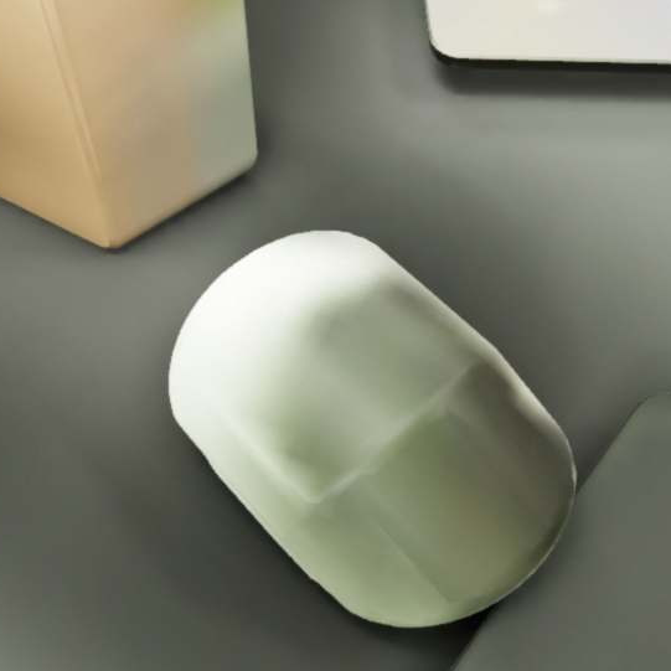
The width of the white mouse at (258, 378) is 0.055 m.
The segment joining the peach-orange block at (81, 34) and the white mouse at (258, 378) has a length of 0.080 m.
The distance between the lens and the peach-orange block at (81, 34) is 0.207 m.
